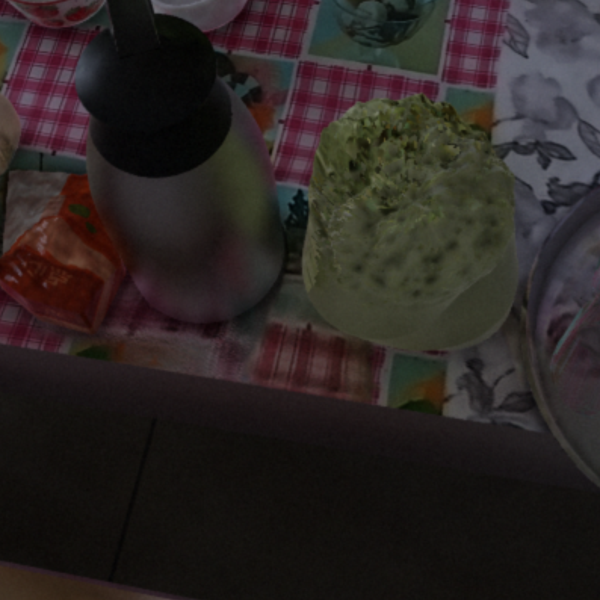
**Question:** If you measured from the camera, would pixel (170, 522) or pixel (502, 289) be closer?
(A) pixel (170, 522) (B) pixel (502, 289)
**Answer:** (B)

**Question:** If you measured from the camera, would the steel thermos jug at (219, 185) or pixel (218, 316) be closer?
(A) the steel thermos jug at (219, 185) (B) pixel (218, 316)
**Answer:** (A)

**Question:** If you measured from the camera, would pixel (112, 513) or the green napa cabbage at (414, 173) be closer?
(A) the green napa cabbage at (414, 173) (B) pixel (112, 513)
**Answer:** (A)

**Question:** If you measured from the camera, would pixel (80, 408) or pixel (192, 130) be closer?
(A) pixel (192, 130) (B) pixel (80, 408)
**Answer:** (A)

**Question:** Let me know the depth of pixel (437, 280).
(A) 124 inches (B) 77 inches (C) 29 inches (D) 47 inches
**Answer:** (C)

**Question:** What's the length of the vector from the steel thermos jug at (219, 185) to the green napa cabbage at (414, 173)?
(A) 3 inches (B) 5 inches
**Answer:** (B)

